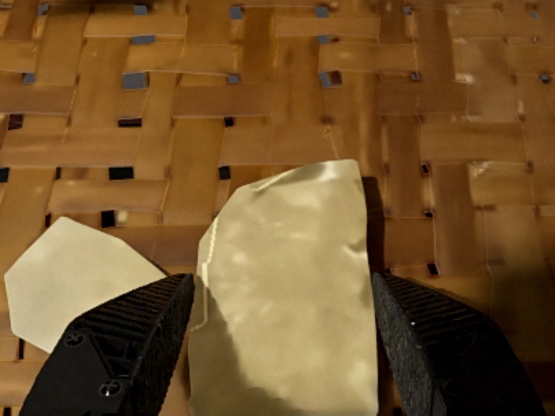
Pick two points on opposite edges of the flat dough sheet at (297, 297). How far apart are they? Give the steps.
Real size ~ 6.8 cm
Edges: (193, 306), (372, 292)
Size in the image = sqrt((372 - 193)**2 + (306 - 292)**2) = 180 px
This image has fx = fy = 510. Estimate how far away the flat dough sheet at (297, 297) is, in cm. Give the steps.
Depth = focal length * real size / size in the image = 510 * 6.8 / 180 = 19.3 cm
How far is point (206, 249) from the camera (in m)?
0.199
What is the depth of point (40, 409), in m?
0.118
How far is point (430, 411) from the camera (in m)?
0.130
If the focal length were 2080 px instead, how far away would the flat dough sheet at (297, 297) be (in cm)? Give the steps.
Depth = focal length * real size / size in the image = 2080 * 6.8 / 180 = 78.6 cm
